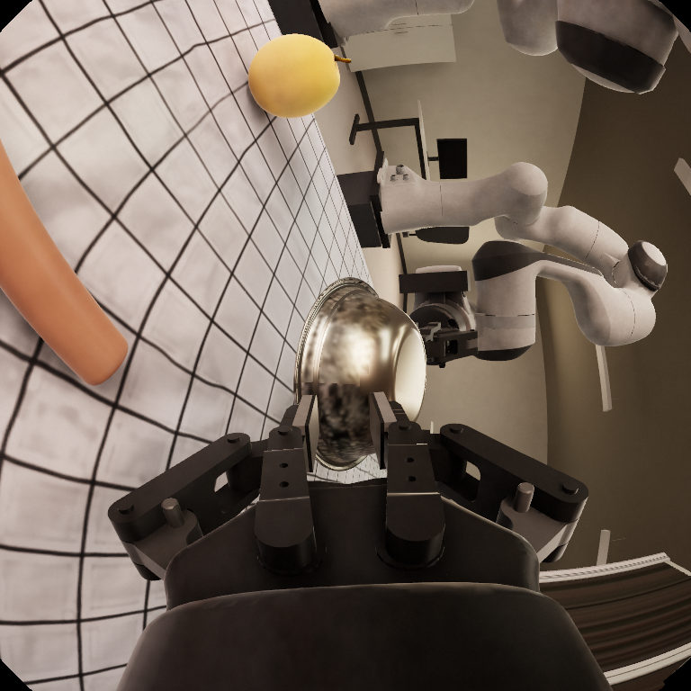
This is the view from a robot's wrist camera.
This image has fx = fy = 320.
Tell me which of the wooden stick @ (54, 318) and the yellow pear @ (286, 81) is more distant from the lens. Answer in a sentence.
From the camera's viewpoint, the farther of the wooden stick @ (54, 318) and the yellow pear @ (286, 81) is the yellow pear.
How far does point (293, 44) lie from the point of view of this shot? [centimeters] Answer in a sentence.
Point (293, 44) is at a depth of 16.4 centimeters.
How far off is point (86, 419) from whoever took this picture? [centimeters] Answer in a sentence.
Point (86, 419) sits 10.7 centimeters from the camera.
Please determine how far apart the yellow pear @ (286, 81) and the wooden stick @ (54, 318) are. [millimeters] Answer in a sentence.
The distance of the yellow pear @ (286, 81) from the wooden stick @ (54, 318) is about 222 millimeters.
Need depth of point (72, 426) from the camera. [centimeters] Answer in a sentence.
In this image, the depth of point (72, 426) is roughly 9.9 centimeters.
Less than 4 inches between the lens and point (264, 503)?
Yes
